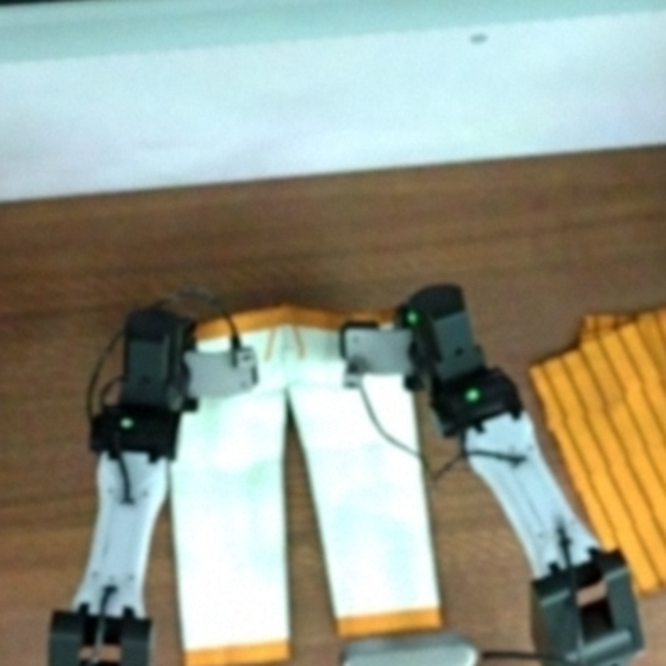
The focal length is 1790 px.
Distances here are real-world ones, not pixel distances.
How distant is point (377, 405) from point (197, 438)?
0.217 metres

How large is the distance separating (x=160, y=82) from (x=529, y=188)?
53.7cm

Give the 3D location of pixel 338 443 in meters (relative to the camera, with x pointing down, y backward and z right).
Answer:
(0.132, -2.149, 0.006)

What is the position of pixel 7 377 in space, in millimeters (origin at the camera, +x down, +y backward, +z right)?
(53, -2168, -391)

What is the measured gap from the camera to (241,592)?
6.855ft

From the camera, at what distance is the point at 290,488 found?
2137 millimetres

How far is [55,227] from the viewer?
7.326 feet

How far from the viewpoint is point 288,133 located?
2.151 metres

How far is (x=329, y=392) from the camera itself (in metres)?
2.147

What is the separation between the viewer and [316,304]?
7.264 ft

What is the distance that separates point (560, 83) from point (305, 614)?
68.9 centimetres

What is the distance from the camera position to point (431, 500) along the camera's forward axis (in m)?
2.139

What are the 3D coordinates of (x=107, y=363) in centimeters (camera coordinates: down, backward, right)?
(3.7, -217.8, -27.3)

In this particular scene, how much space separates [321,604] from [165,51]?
2.171ft

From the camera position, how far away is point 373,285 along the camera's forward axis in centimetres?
222.5

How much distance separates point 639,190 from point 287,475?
0.586 m

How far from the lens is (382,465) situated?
214.6cm
